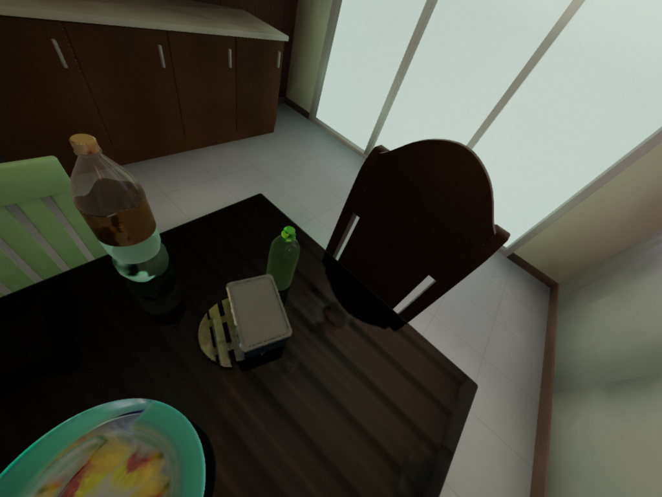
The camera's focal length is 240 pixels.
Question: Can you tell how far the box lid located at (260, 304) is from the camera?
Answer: The z-distance from the camera to the box lid located at (260, 304) is 570 mm.

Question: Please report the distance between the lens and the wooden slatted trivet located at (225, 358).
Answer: Seen from the camera, the wooden slatted trivet located at (225, 358) lies at a depth of 543 mm.

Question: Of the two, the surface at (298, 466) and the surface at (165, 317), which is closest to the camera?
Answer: Of the surface at (298, 466) and the surface at (165, 317), the one in front from the camera's view is the surface at (298, 466).

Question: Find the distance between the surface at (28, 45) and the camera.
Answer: The surface at (28, 45) is at a depth of 1184 mm.

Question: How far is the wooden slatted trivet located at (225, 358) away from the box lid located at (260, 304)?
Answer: Measured point to point, the wooden slatted trivet located at (225, 358) and the box lid located at (260, 304) are 138 mm apart.

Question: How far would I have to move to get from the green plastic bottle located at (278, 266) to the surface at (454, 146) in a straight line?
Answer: The distance from the green plastic bottle located at (278, 266) to the surface at (454, 146) is 515 mm.

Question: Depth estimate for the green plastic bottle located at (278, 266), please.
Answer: The green plastic bottle located at (278, 266) is at a depth of 602 mm.

